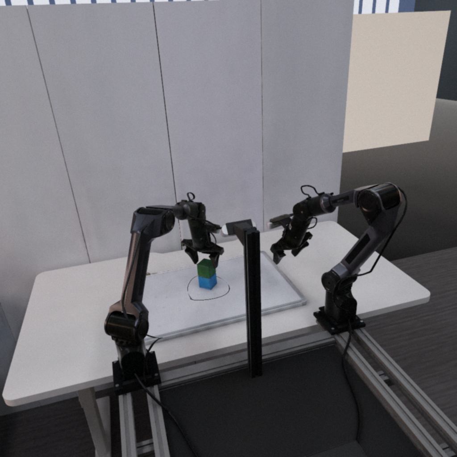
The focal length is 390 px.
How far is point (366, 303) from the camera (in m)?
1.353
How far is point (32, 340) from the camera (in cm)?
126.5
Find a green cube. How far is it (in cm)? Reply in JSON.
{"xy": [205, 269], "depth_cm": 140.5}
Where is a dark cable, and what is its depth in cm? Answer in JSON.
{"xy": [155, 400], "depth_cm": 93.8}
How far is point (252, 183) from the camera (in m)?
1.779
